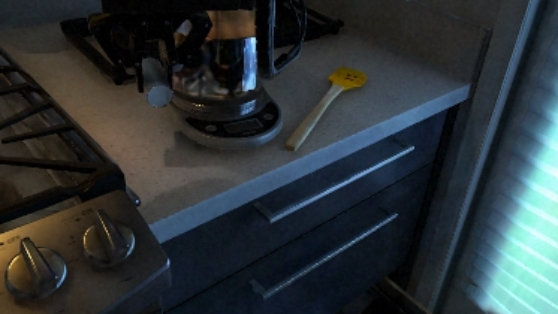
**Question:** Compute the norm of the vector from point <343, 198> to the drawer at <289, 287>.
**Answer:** 0.193 m

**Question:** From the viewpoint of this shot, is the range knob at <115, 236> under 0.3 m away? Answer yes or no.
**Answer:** No

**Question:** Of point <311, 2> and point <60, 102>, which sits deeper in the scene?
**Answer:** Point <311, 2>

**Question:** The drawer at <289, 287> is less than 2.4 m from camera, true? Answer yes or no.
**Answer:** Yes

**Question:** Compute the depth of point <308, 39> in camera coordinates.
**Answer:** 1.098 m

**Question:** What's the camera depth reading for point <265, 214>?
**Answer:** 0.750 m

